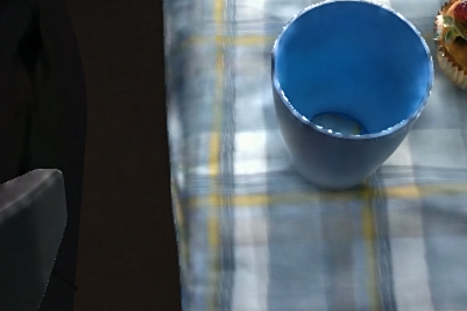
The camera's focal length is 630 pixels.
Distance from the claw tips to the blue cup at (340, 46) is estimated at 25 centimetres.
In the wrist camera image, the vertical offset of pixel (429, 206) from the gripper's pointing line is 14 centimetres down.
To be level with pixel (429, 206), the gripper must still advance 23 centimetres.
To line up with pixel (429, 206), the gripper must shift right.
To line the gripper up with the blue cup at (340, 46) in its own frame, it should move 3 centimetres right and 4 centimetres down.
